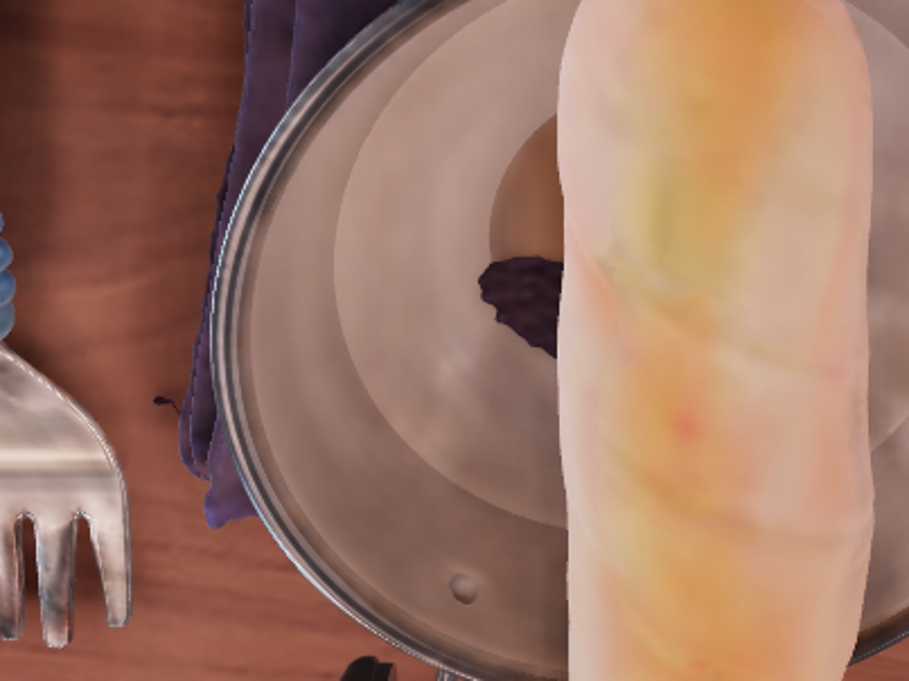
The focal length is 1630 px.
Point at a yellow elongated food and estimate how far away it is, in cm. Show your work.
Pixel: (774, 483)
Endpoints: (557, 347), (868, 345)
Apparent span = √((868 - 557)² + (347 - 345)²) = 311 px
True span ≈ 3.0 cm
Distance from the camera = focal length · true span / apparent span = 1630 · 3.0 / 311 = 15.7 cm
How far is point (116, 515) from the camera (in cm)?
22.4
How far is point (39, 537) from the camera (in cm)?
22.4
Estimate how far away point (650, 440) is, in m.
0.155
